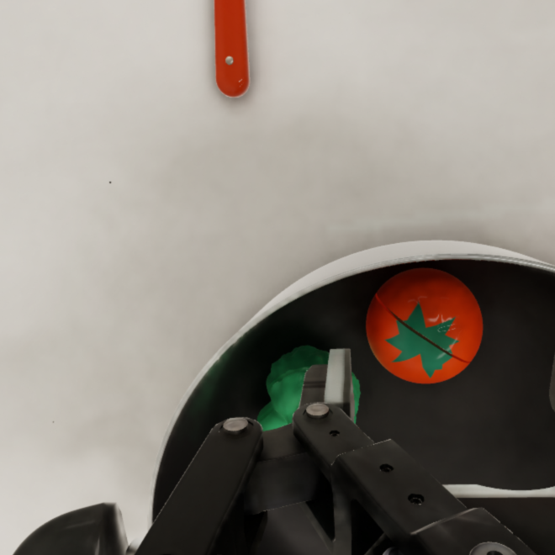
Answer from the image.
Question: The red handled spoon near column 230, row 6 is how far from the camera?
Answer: ~26.7cm

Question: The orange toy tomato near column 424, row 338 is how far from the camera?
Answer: ~23.6cm

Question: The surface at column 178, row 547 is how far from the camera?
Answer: ~8.1cm

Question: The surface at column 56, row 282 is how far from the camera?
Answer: ~31.9cm

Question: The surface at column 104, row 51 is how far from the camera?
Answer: ~29.3cm

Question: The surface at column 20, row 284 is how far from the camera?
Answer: ~32.4cm

